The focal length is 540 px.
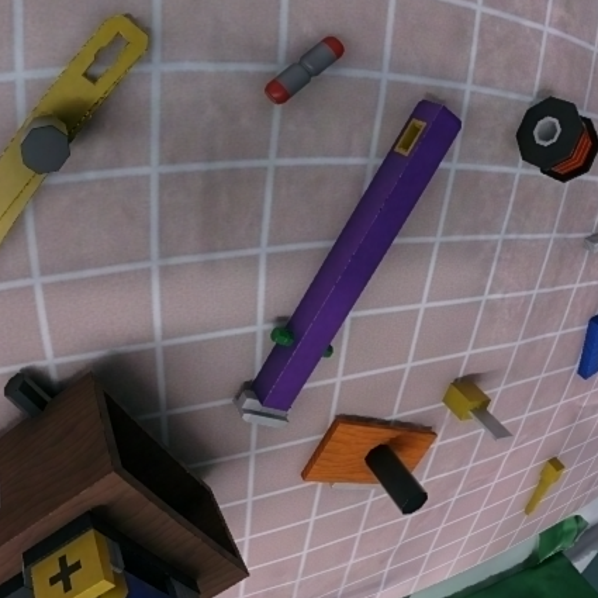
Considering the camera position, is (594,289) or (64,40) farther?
(594,289)

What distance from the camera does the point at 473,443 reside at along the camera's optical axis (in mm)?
389

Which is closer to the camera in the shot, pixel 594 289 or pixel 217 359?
pixel 217 359

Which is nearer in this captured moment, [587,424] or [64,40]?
[64,40]

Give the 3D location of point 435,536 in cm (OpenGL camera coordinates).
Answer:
(12.6, -21.2, -44.4)

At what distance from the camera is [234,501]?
0.301 m

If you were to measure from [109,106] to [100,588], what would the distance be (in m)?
0.163

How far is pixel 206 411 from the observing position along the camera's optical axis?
0.259 meters

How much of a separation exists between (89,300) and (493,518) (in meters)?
0.449

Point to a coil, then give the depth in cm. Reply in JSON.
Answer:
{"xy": [552, 128], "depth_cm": 24.8}

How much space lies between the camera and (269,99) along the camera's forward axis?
0.200m

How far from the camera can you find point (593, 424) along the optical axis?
48.5 cm

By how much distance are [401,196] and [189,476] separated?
167 millimetres

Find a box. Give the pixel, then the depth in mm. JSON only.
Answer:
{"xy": [45, 486], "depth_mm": 171}

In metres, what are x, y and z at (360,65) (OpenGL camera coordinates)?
(0.026, 0.097, -0.209)

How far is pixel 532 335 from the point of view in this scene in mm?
352

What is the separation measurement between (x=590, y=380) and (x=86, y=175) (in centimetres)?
43.4

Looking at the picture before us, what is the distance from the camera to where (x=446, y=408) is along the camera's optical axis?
1.140ft

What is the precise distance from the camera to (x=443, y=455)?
0.377m

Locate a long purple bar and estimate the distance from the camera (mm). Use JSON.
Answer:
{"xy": [324, 293], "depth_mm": 240}
